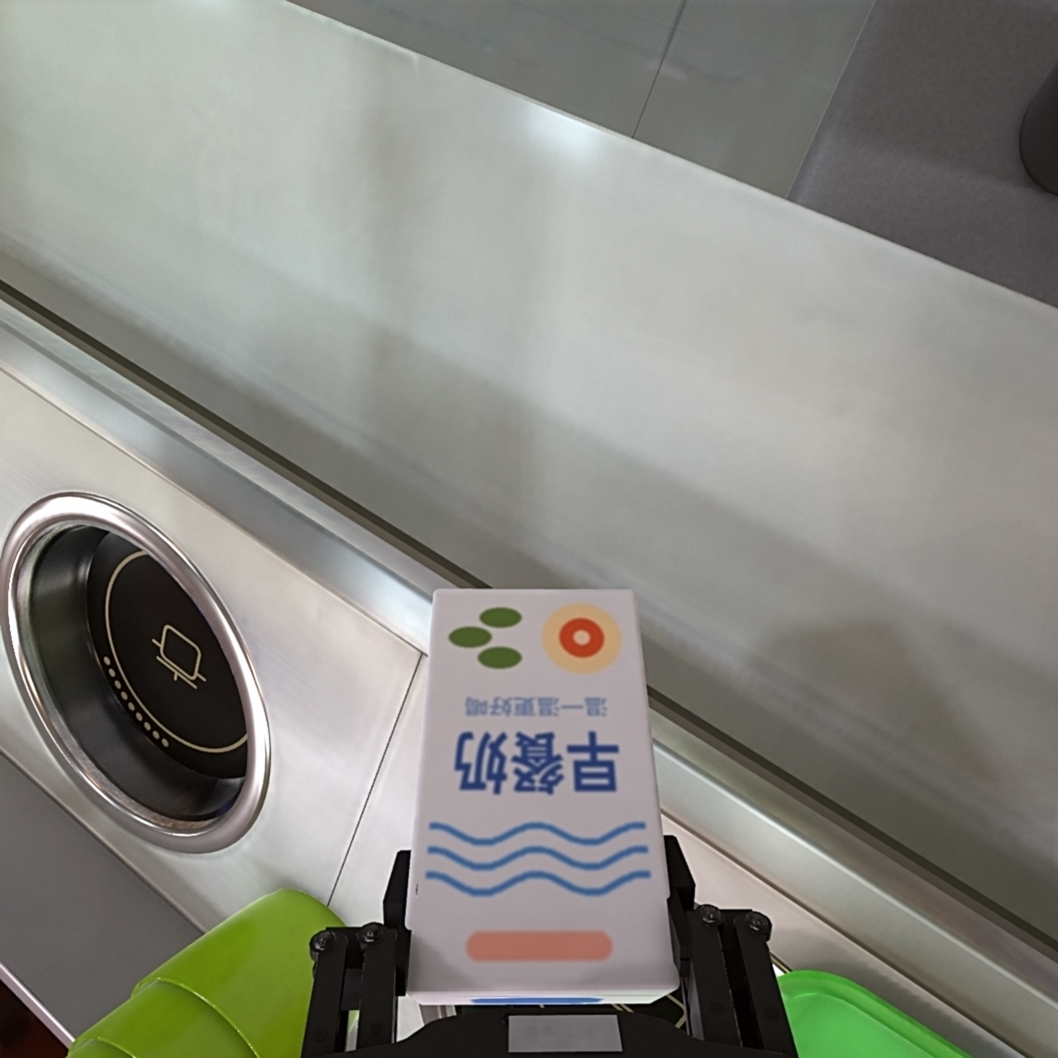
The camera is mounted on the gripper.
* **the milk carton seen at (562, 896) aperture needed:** 6.1 cm.
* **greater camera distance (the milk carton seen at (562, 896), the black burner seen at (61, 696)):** The black burner.
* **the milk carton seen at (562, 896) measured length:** 10.4 cm.
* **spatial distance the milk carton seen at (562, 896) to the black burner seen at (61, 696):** 46.7 cm.
